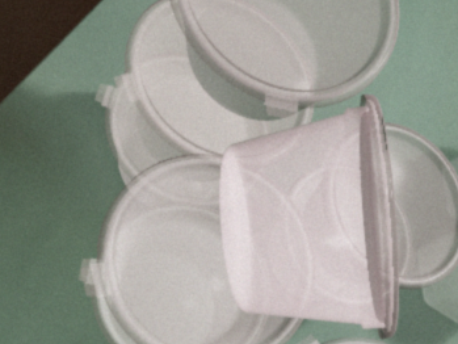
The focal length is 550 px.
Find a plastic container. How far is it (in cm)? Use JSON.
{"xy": [320, 225], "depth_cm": 13.9}
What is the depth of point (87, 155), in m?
0.260
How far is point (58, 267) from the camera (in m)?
0.242
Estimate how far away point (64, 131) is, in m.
0.258
